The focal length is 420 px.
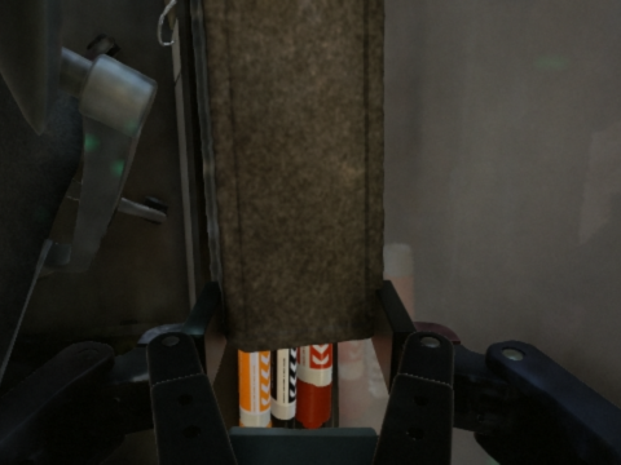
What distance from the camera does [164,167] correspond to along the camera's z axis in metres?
1.052

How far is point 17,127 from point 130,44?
2.646ft

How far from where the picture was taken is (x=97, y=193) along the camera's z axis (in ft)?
0.651

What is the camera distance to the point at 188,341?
4.23 inches

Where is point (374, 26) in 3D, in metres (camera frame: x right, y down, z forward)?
(0.019, -0.062, 0.128)

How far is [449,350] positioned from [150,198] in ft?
3.344

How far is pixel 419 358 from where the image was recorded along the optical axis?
10.2cm

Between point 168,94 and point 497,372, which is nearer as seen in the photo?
point 497,372

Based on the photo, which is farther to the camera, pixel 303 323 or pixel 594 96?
pixel 303 323

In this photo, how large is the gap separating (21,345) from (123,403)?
1.056 metres

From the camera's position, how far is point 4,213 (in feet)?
0.997

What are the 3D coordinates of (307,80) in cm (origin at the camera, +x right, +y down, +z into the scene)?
(-0.1, -4.6, 12.8)

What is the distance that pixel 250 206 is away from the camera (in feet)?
0.433

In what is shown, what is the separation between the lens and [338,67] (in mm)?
129

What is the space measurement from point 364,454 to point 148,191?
1063 millimetres

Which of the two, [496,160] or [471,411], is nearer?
[471,411]

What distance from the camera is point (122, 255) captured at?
3.410ft
